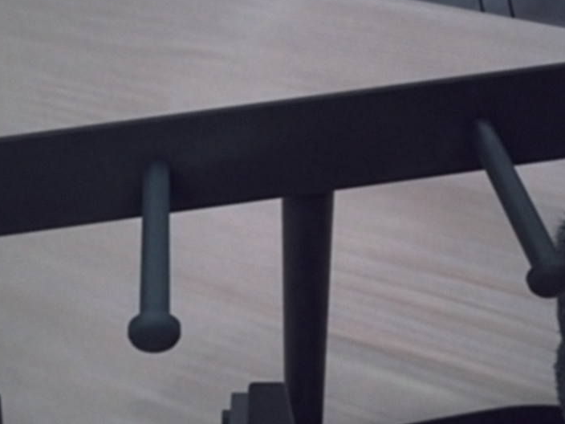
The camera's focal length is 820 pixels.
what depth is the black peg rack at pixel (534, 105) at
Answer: That's 6.3 inches.
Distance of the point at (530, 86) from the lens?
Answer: The camera is 6.2 inches from the point at (530, 86).
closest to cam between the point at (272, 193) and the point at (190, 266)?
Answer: The point at (272, 193) is nearer.
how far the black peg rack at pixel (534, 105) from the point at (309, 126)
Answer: Estimated: 1.8 inches.
